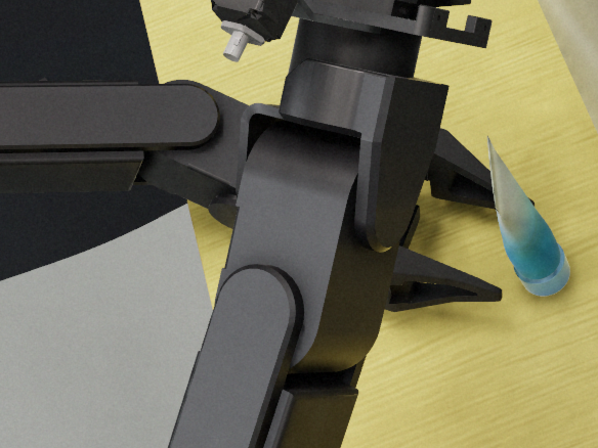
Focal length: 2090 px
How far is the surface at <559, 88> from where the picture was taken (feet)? ~5ft.
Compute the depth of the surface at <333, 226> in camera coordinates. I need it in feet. ~3ft.
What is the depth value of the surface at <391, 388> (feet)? ~4ft.
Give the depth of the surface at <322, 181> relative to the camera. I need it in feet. ~3ft.
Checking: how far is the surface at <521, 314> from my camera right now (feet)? ~4ft.
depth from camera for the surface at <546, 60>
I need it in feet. ~5ft.
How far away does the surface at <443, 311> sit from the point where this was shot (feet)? ~5ft.
